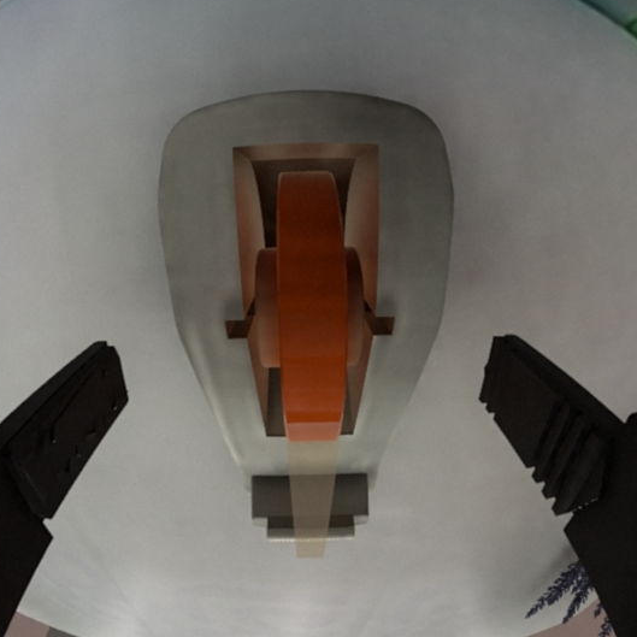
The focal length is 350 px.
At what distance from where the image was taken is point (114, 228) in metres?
0.100

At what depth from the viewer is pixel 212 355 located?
66mm

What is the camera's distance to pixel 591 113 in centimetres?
9.2

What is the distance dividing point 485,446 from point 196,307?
14.0 centimetres

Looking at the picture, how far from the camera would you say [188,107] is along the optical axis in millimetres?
90

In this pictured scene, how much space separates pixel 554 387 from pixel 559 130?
0.345 ft

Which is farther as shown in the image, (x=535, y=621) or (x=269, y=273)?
(x=535, y=621)

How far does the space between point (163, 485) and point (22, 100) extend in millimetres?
177

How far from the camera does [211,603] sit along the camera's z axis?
0.184 metres

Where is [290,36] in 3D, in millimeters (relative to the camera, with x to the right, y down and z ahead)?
(-6, -88, 84)

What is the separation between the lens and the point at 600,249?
0.111m

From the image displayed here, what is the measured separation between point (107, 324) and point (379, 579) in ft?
0.695

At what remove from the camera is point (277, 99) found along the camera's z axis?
49 mm

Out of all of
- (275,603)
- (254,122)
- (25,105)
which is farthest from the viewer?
(275,603)

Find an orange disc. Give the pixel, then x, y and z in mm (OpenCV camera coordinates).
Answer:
[304,325], at (-2, 1, 47)

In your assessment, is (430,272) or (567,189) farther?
(567,189)

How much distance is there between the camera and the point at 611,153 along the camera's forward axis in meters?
0.097

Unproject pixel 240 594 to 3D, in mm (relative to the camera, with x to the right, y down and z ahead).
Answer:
(-49, 183, 177)
